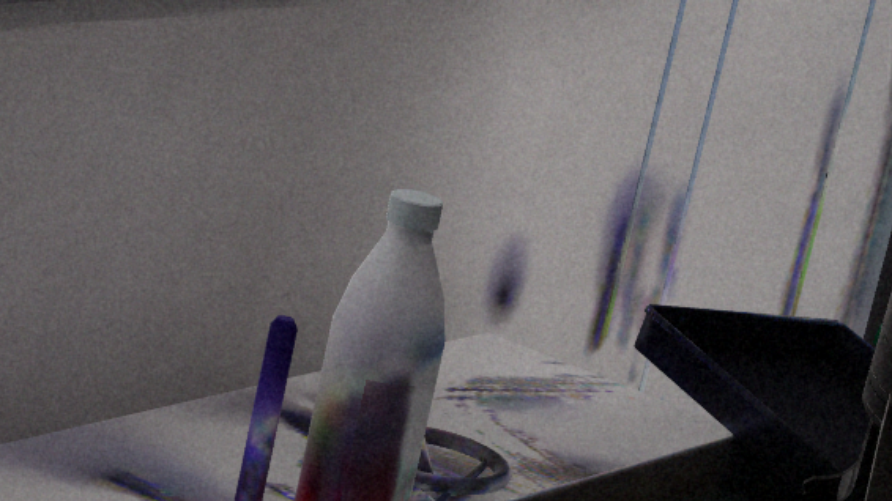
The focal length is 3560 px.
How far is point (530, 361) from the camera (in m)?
2.518
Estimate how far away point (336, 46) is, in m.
2.261
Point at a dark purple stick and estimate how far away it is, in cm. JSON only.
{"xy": [279, 342], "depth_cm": 201.4}
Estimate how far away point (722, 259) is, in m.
2.848
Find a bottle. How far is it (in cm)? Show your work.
Location: (374, 415)
Endpoints: (322, 367), (434, 390)
Span in the image = √((434 - 322)² + (390 - 367)²) = 114 px
Actual span ≈ 6.5 cm
Distance from the camera = focal length × actual span / span in the image = 3560 × 6.5 / 114 = 203.0 cm
